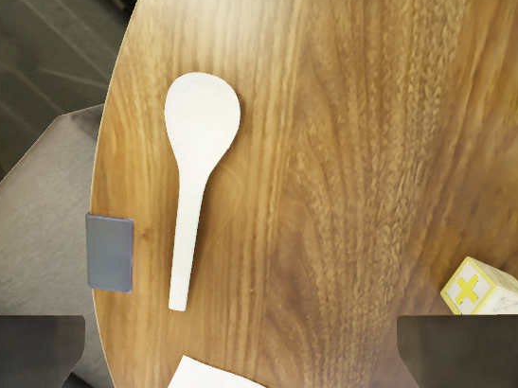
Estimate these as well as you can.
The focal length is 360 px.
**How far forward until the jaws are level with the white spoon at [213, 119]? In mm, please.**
approx. 79 mm

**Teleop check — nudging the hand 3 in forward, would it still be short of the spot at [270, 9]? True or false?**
false

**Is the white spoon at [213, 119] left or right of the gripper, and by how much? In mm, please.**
left: 16 mm

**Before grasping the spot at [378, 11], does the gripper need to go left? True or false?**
false

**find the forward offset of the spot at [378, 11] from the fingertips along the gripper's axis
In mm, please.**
approx. 60 mm

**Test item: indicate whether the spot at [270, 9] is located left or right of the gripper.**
right

